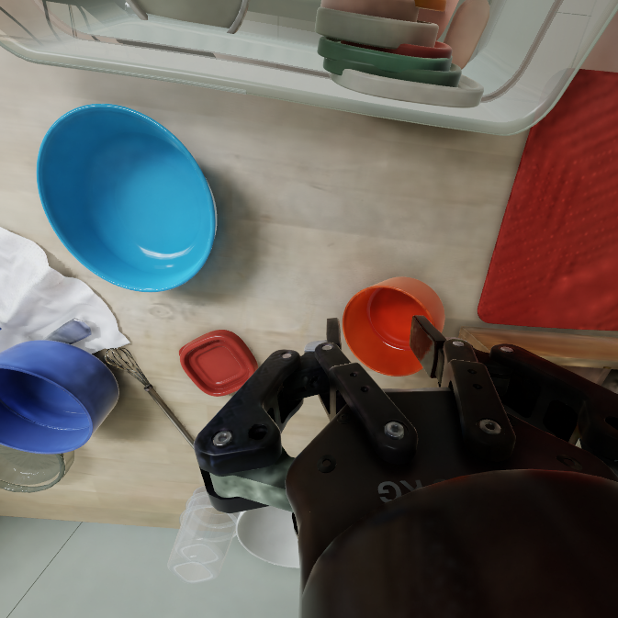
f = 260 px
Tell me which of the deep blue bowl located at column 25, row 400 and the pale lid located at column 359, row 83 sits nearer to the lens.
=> The pale lid.
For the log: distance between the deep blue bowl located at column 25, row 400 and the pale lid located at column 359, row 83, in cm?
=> About 41.8 cm.
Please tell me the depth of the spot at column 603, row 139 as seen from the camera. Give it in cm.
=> About 19.0 cm.
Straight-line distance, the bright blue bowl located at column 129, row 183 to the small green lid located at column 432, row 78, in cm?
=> About 22.6 cm.
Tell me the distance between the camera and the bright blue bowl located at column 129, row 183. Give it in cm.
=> About 21.9 cm.
